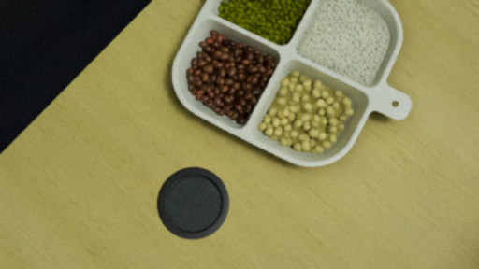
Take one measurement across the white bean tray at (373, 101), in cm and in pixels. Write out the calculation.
Actual size ≈ 17.5 cm
Opposite edges: (172, 83), (387, 83)
Apparent size = 387 − 172 = 215 px
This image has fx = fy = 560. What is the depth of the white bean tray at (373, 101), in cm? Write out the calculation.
Distance = focal length × actual size / apparent size = 560 × 17.5 / 215 = 45.6 cm
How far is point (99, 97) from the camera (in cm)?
48.1
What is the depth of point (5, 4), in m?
0.445
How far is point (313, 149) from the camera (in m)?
0.458
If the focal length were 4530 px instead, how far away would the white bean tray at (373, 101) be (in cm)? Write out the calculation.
Distance = focal length × actual size / apparent size = 4530 × 17.5 / 215 = 368.7 cm
